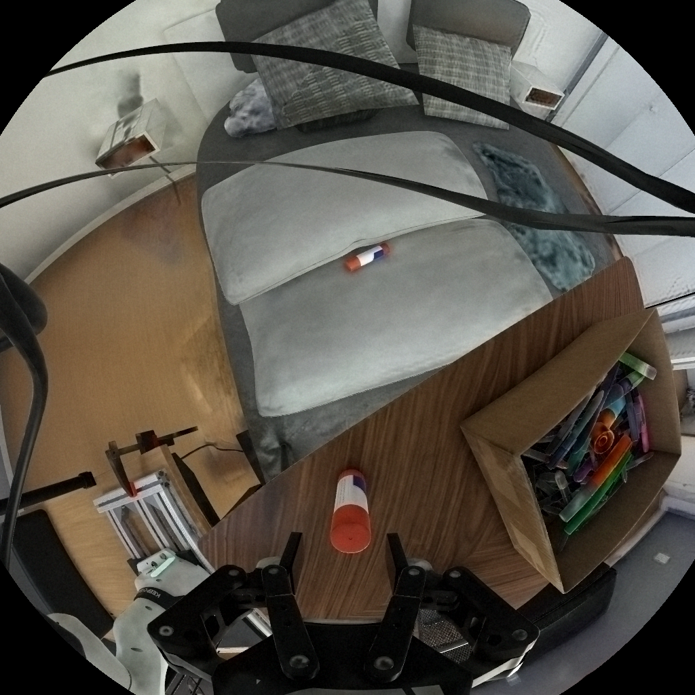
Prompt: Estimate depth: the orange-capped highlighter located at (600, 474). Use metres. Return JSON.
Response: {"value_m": 0.176}

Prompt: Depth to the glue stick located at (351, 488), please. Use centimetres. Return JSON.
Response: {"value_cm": 20.7}

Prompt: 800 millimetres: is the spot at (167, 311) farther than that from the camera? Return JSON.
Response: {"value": true}

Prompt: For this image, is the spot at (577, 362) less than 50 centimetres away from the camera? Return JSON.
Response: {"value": true}

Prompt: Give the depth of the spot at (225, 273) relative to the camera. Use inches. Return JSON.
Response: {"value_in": 19.8}

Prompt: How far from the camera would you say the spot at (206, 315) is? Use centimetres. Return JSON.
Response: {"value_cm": 126.6}

